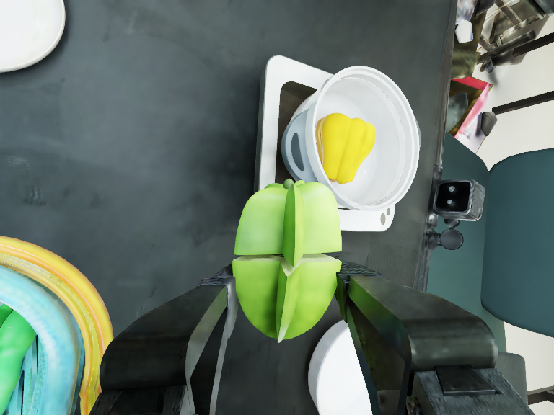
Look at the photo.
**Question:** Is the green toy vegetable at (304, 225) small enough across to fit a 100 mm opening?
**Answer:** yes

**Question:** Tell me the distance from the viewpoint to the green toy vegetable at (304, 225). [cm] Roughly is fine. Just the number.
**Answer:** 12

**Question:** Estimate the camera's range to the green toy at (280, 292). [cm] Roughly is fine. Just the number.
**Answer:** 12

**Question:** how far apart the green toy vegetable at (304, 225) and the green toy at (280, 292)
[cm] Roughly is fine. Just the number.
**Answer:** 3

